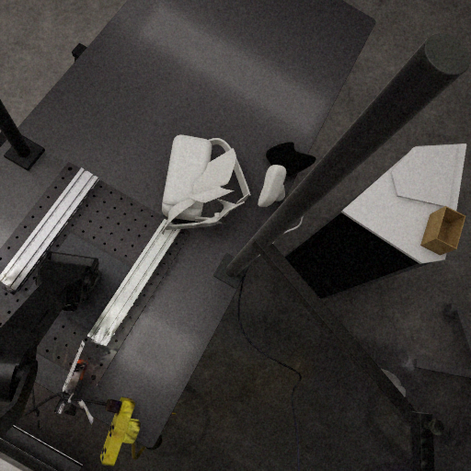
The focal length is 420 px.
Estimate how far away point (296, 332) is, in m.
1.74
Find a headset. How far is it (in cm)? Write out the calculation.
Location: (190, 166)
Edges: (165, 184), (247, 184)
Size in the image = 247 − 165 = 82 px
Physical size ≈ 18.3 cm
Depth = focal length × physical size / size in the image = 420 × 18.3 / 82 = 93.7 cm
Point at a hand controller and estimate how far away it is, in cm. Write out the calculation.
Location: (276, 178)
Edges: (269, 205), (281, 165)
Size in the image = √((281 − 269)² + (205 − 165)²) = 42 px
Physical size ≈ 9.0 cm
Depth = focal length × physical size / size in the image = 420 × 9.0 / 42 = 90.0 cm
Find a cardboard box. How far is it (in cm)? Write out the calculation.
Location: (441, 235)
Edges: (436, 253), (450, 208)
Size in the image = √((450 − 436)² + (253 − 208)²) = 47 px
Physical size ≈ 12.3 cm
Depth = focal length × physical size / size in the image = 420 × 12.3 / 47 = 109.9 cm
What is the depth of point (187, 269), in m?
0.89
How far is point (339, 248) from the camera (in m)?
1.30
